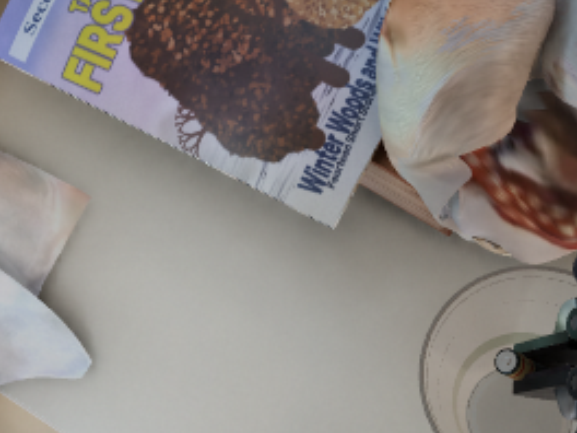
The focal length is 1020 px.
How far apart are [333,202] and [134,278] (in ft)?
0.424

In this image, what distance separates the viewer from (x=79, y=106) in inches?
23.98

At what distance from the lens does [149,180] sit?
587mm

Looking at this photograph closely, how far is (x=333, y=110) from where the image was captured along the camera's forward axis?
51.6cm

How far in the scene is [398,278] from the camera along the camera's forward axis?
547 mm

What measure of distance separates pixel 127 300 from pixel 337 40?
0.184m

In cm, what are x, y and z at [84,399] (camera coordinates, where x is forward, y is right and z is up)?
(55.0, -11.1, -9.9)

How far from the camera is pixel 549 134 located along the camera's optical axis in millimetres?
492

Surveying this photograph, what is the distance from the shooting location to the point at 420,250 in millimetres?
550

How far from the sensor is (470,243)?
1.797 ft

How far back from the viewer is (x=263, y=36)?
20.96 inches

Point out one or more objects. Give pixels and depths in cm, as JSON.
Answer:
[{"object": "crumpled cloth", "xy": [558, 112], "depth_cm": 49.1}]

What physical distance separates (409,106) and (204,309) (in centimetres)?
17.2

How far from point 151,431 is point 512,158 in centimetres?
23.3

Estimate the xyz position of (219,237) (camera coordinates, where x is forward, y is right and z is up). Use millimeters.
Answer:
(569, -39, -12)
